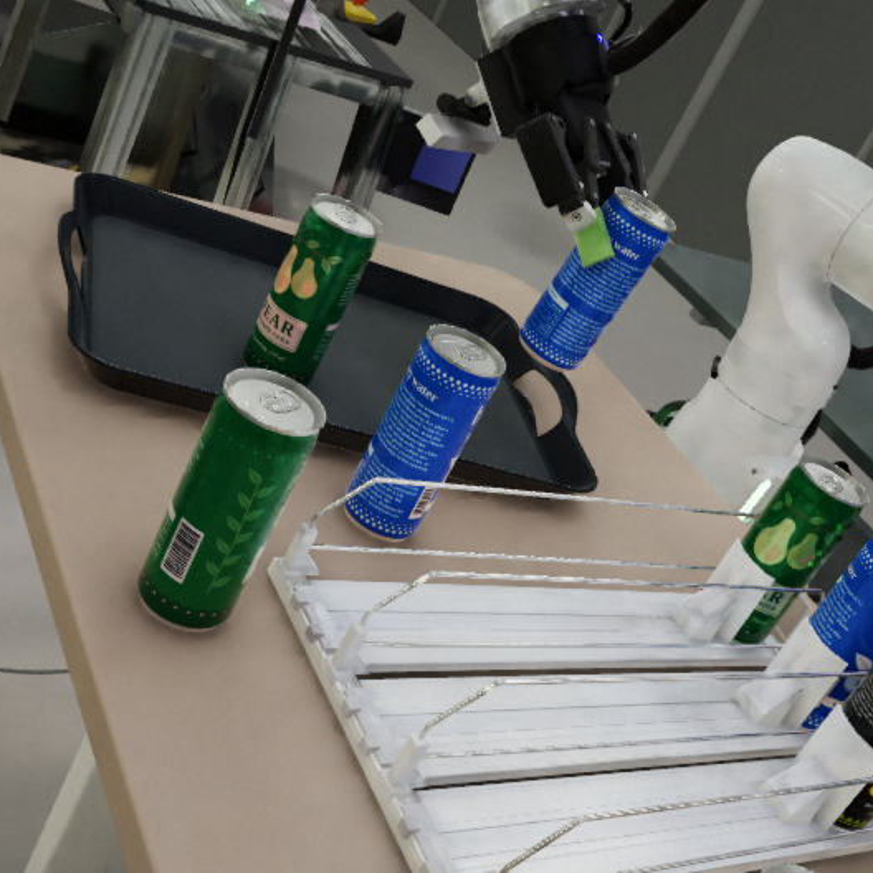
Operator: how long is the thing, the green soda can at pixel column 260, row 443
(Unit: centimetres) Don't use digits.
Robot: Fourteen centimetres.
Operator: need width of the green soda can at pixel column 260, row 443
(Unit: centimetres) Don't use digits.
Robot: Five centimetres.
